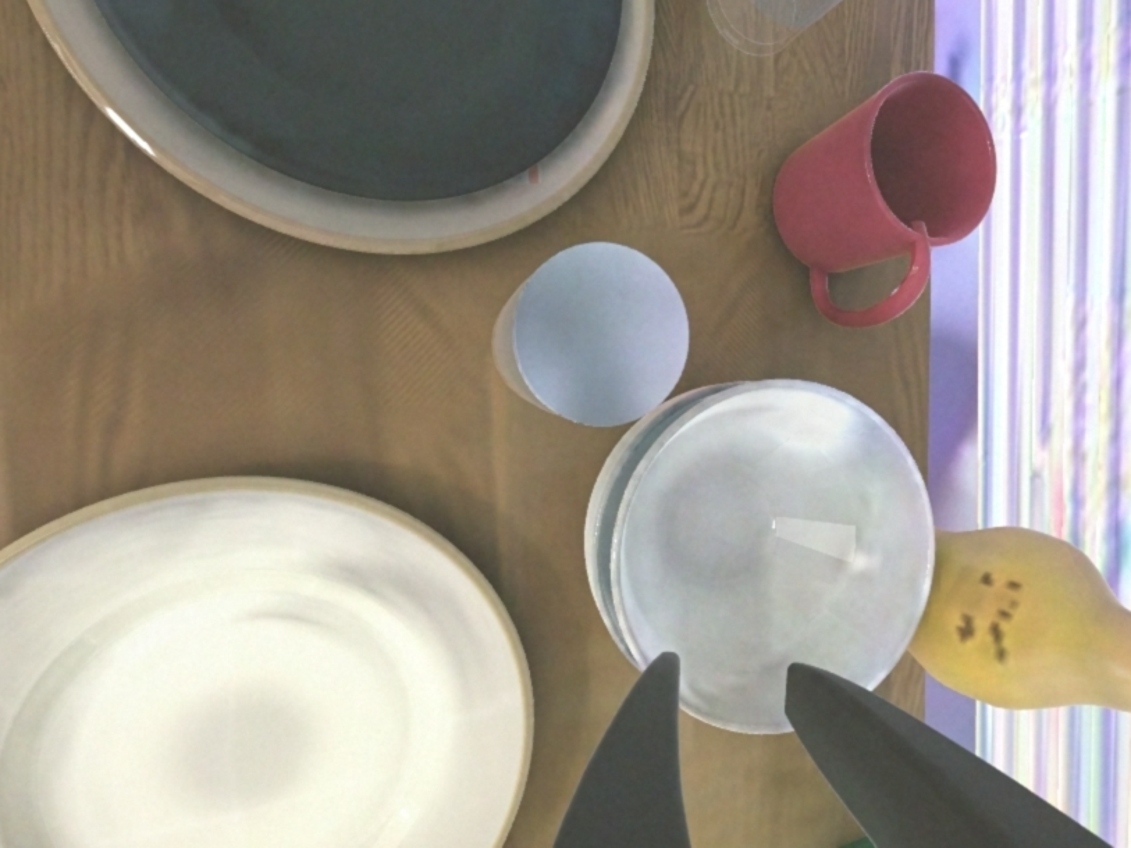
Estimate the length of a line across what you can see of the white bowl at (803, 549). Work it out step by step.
Actual size ≈ 15.3 cm
Opposite edges: (621, 631), (920, 476)
Size in the image = √((920 - 621)² + (631 - 476)²) = 337 px
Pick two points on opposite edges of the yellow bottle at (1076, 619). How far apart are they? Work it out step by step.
Actual size ≈ 6.2 cm
Opposite edges: (1057, 707), (1090, 558)
Size in the image = √((1090 - 1057)² + (707 - 558)²) = 153 px
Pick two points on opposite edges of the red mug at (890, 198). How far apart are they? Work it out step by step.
Actual size ≈ 8.4 cm
Opposite edges: (836, 121), (931, 255)
Size in the image = √((931 - 836)² + (255 - 121)²) = 164 px
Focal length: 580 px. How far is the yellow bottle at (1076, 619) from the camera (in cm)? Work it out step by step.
Depth = focal length × actual size / size in the image = 580 × 6.2 / 153 = 23.5 cm
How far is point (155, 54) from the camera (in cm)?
22.4
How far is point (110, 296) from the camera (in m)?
0.25
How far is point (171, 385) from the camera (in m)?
0.26
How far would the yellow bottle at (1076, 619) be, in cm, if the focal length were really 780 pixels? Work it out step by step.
Depth = focal length × actual size / size in the image = 780 × 6.2 / 153 = 31.6 cm
